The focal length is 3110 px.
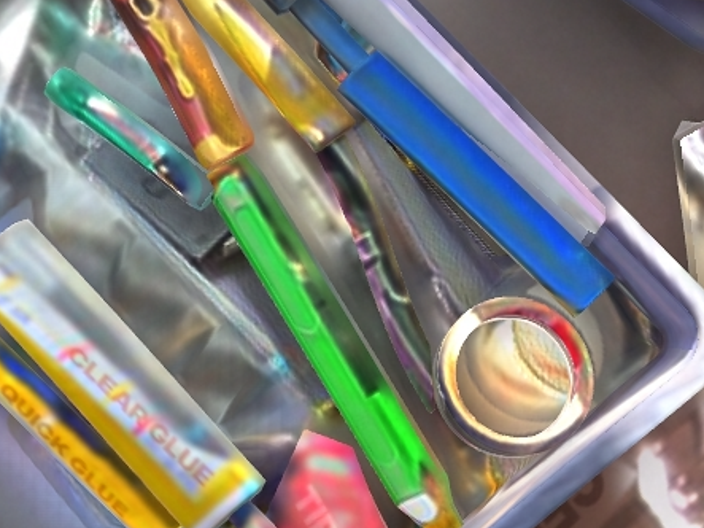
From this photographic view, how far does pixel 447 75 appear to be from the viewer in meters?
1.047

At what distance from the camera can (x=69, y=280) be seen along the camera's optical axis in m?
1.064

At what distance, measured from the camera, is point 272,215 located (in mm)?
1073

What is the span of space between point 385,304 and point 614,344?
0.082m

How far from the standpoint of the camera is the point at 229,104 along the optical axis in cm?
107.7

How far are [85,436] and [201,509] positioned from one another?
4.8 cm

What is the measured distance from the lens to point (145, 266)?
3.567 feet

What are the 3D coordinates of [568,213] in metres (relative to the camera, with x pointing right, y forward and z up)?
(0.074, 1.062, 0.017)

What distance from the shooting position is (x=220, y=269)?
3.578 feet

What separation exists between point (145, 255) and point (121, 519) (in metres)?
0.094

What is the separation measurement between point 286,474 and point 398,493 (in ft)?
0.129

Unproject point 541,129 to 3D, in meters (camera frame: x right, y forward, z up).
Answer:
(0.063, 1.040, 0.045)

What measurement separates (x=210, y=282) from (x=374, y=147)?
7.5 centimetres

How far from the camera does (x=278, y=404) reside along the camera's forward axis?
1.086m

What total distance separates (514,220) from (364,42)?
82mm

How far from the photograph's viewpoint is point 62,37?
1.096 m

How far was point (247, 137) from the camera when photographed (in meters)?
1.076

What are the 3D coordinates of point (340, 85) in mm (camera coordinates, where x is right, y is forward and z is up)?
(-4, 1079, 62)
